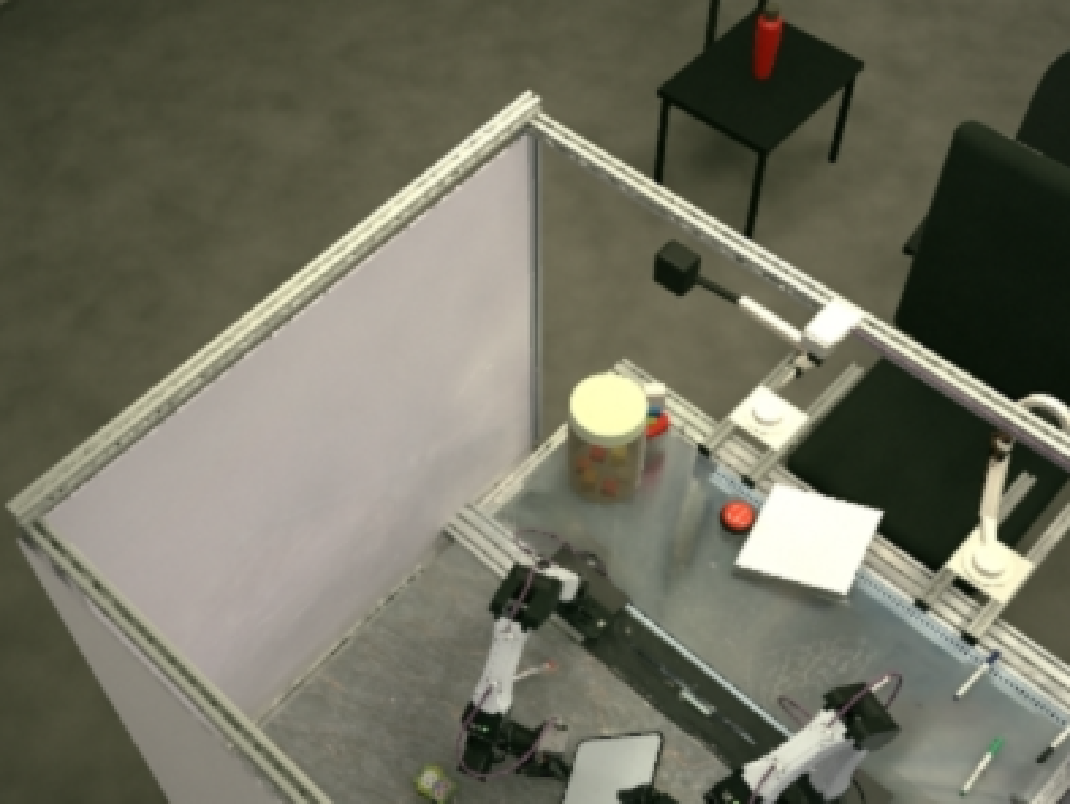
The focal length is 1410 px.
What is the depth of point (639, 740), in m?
2.54
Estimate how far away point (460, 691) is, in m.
2.75
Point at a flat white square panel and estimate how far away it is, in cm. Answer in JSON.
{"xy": [797, 550], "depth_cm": 289.3}
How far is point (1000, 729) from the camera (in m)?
2.66
